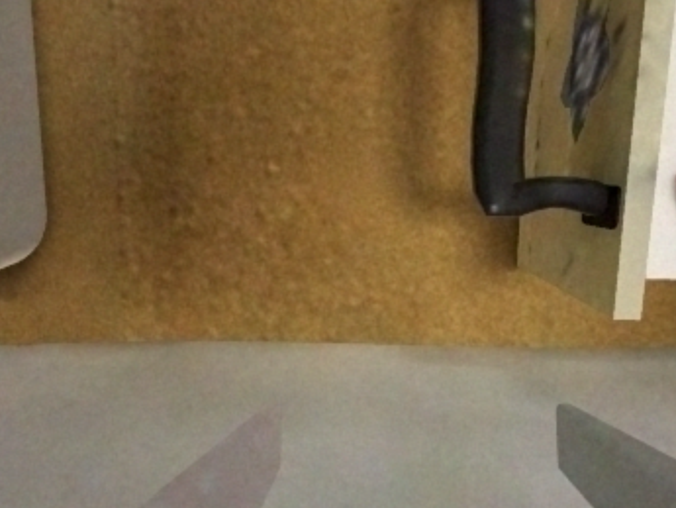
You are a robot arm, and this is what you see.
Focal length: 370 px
Question: how far till the fingertips are even with pixel (439,257)
No need to be exact.
Answer: 28 cm

Question: Sighting down the gripper, is pixel (296,469) within 4 cm of that line? Answer yes or no.
Answer: no

Question: Along the line the hand is pointing, how far ahead of the fingertips does pixel (296,469) lie? No need to be exact.
Answer: 10 cm

Question: quick check: pixel (439,257) left or right of the tool tip
Answer: right

